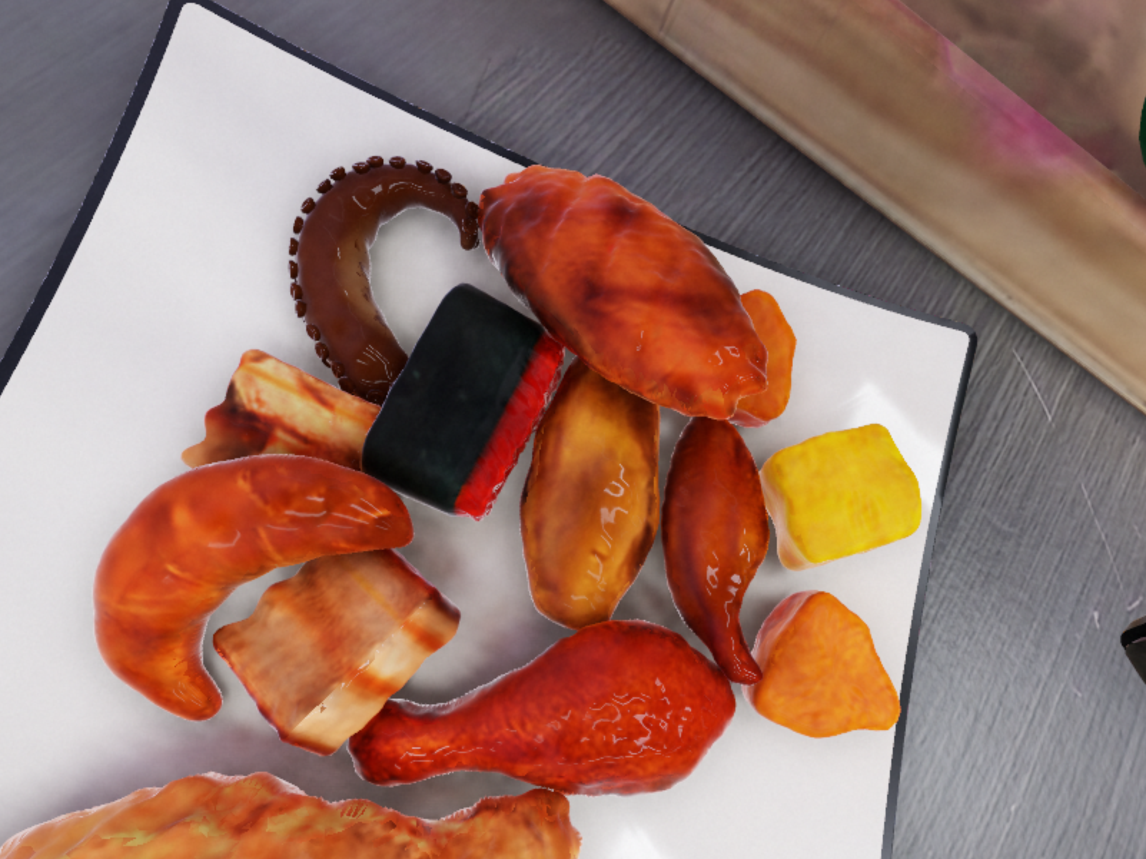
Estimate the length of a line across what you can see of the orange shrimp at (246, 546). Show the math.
True size ≈ 5.6 cm
Edges: (108, 669), (339, 465)
Apparent size = √((339 - 108)² + (669 - 465)²) = 308 px
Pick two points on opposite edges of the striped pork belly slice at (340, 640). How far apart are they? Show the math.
True size ≈ 3.3 cm
Edges: (287, 578), (389, 697)
Apparent size = √((389 - 287)² + (697 - 578)²) = 157 px
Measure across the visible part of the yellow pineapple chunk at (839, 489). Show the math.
True size ≈ 2.9 cm
Edges: (823, 434), (858, 553)
Apparent size = √((858 - 823)² + (553 - 434)²) = 124 px
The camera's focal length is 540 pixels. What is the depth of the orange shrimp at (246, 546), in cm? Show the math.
Depth = focal length × true size / apparent size = 540 × 5.6 / 308 = 9.8 cm
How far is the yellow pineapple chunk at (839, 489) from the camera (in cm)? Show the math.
Depth = focal length × true size / apparent size = 540 × 2.9 / 124 = 12.6 cm
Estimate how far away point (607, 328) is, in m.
0.11
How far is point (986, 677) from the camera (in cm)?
16.7
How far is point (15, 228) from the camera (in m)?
0.13
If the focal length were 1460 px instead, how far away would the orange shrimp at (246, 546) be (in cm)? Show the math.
Depth = focal length × true size / apparent size = 1460 × 5.6 / 308 = 26.5 cm
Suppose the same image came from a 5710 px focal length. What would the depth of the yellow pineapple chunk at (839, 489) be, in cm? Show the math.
Depth = focal length × true size / apparent size = 5710 × 2.9 / 124 = 133.5 cm
